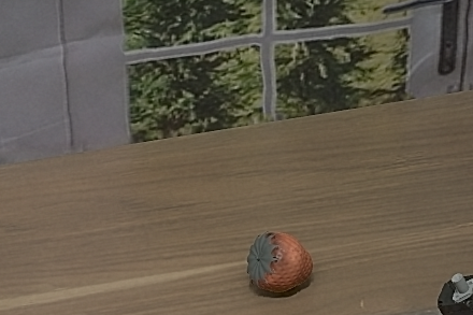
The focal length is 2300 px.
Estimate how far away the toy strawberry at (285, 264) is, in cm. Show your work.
Real size ≈ 4.9 cm
Opposite edges: (249, 253), (311, 272)
Apparent size = √((311 − 249)² + (272 − 253)²) = 65 px
Depth = focal length × real size / apparent size = 2300 × 4.9 / 65 = 173.4 cm
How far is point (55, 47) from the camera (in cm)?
183.4
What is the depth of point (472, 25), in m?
1.878
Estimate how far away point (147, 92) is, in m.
1.877
